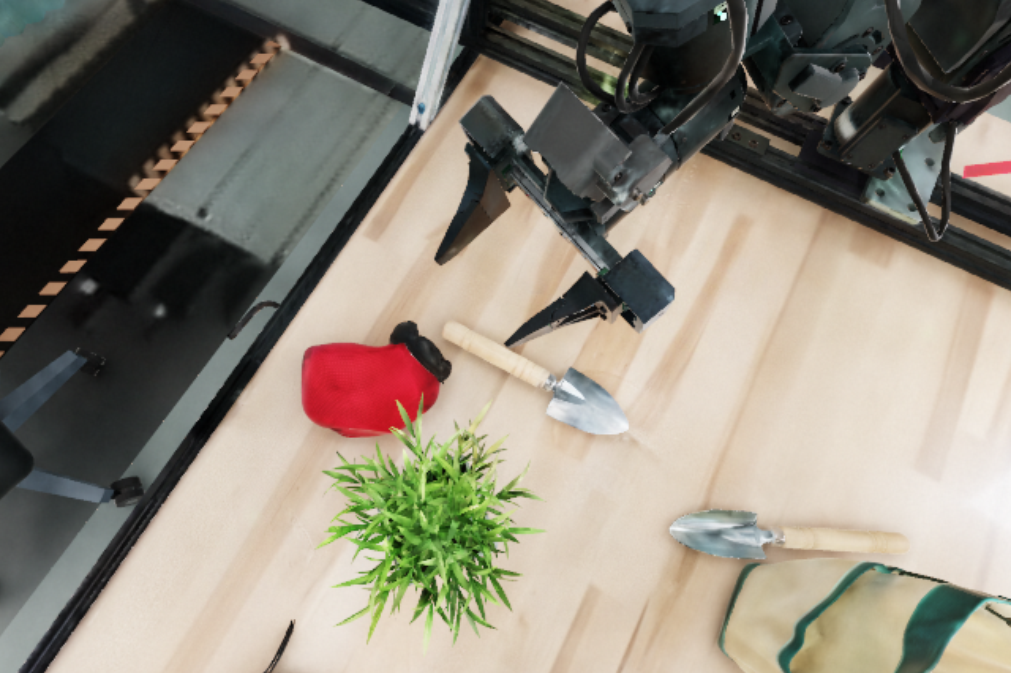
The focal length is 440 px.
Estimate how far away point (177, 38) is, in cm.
154.9
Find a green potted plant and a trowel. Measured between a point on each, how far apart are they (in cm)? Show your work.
Green potted plant: at (416, 528), depth: about 22.4 cm
Trowel: at (590, 403), depth: about 36.1 cm
Gap across the image: about 13.8 cm
Depth gap = 36.1 - 22.4 = 13.7 cm
Straight-line distance = sqrt(gap across the image^2 + depth gap^2) = sqrt(13.8^2 + 13.7^2) = 19.4 cm
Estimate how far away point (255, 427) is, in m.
0.362
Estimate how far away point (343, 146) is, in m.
1.466
